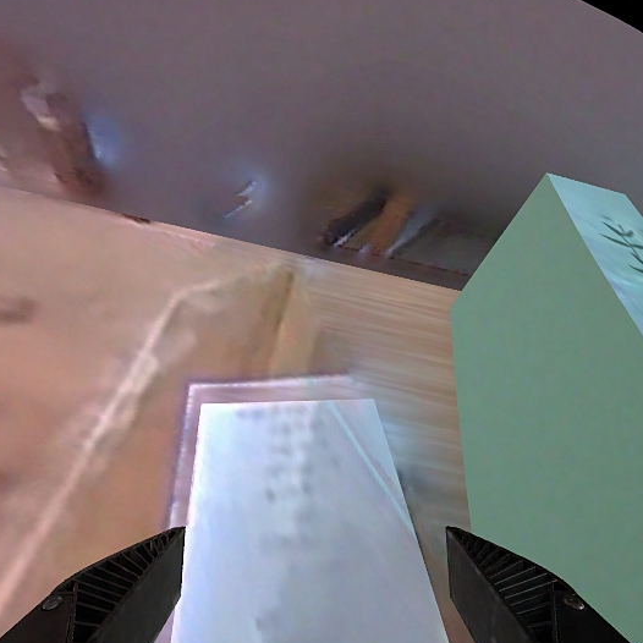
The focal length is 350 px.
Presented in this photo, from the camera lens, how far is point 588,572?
14.9cm

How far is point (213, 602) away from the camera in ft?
0.618

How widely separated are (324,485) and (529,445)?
125 mm

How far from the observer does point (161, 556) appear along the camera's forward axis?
0.126 meters

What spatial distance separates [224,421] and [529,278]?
0.758 feet

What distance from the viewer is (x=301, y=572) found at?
0.203 meters

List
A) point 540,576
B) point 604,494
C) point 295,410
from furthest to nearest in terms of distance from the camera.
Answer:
point 295,410, point 604,494, point 540,576

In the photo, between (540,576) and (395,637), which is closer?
(540,576)

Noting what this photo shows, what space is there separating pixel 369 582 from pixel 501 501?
0.090m

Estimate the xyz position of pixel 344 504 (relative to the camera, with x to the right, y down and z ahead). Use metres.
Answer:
(0.014, 0.116, 0.230)

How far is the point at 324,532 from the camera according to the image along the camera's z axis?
21.8cm

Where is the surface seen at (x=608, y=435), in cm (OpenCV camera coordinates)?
(12.3, 4.8, 15.4)

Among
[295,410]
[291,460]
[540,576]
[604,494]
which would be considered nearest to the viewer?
[540,576]

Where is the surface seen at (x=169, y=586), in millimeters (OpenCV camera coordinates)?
(-56, 96, 133)

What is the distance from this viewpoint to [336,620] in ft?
0.636

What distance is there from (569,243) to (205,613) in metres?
0.284

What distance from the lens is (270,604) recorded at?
0.192 m

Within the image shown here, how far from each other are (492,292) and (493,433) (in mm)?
112

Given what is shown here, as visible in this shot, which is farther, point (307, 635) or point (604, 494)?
point (307, 635)

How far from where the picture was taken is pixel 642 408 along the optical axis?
0.142m

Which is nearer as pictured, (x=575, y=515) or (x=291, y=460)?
(x=575, y=515)

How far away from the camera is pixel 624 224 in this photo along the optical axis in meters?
0.221
